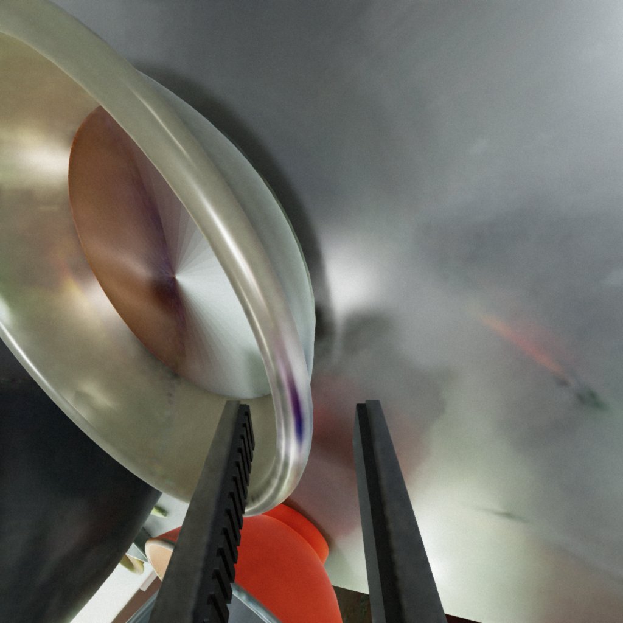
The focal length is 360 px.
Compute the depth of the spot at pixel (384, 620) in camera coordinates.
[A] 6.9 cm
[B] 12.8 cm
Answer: [A]
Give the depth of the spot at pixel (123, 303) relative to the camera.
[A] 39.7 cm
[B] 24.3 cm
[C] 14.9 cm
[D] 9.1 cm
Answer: [B]
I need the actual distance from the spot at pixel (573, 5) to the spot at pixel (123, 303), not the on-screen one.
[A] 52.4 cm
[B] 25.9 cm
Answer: [B]
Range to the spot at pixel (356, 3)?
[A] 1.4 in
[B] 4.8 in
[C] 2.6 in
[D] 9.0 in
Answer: [B]
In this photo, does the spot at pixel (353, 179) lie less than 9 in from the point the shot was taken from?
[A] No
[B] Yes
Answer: [B]
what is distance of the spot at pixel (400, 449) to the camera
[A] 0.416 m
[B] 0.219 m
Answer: [B]
